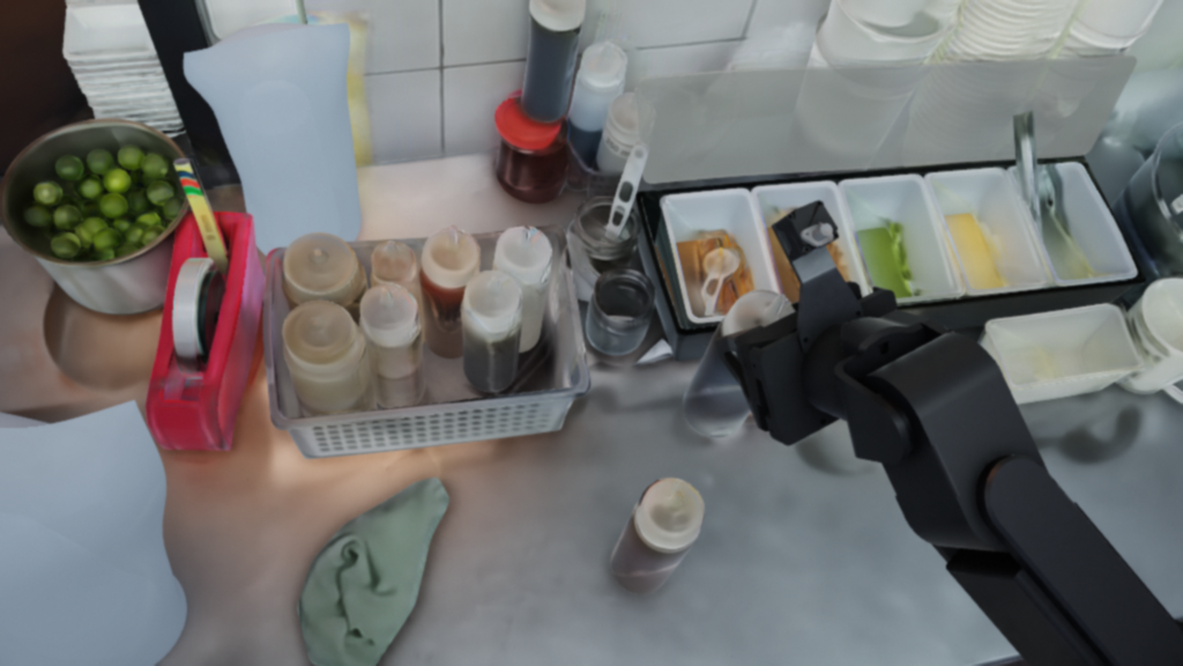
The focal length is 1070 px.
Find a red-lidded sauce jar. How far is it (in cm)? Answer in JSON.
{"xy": [530, 179], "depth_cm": 107.7}
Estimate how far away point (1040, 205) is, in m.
1.114
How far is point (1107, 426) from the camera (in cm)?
106.0
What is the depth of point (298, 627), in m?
0.892
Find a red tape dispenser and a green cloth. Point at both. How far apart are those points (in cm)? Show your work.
Red tape dispenser: pixel (194, 367), depth ≈ 90.7 cm
Green cloth: pixel (335, 618), depth ≈ 87.3 cm
Offset in the image plane ≈ 24.1 cm
Depth offset = 90.7 − 87.3 = 3.4 cm
Distance = √(offset in the image plane² + depth offset²) = √(24.1² + 3.4²) = 24.3 cm
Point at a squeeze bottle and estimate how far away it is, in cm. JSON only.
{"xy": [589, 97], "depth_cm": 101.1}
